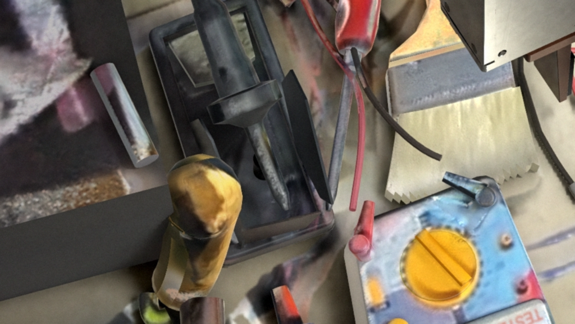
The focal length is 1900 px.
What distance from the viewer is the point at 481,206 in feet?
3.37

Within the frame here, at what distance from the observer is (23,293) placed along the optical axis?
1050 millimetres

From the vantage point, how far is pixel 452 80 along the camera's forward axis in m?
1.08

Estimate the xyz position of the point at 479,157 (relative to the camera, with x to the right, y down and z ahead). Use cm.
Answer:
(10.8, -0.3, 106.7)

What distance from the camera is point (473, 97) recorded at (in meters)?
1.07

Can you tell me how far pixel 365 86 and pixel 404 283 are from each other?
117 millimetres

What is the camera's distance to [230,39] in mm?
1022

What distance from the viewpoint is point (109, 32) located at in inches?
37.48

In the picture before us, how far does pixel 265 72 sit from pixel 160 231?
0.426 feet

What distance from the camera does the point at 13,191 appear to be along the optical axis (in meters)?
0.93

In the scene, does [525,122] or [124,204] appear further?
[525,122]

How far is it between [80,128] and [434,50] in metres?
0.24

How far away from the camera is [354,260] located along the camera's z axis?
3.370 ft

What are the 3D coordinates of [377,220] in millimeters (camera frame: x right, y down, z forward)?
(48, 31, 1024)

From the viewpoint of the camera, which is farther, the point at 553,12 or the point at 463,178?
the point at 463,178

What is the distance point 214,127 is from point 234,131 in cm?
1.2

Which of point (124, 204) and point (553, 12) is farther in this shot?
point (124, 204)
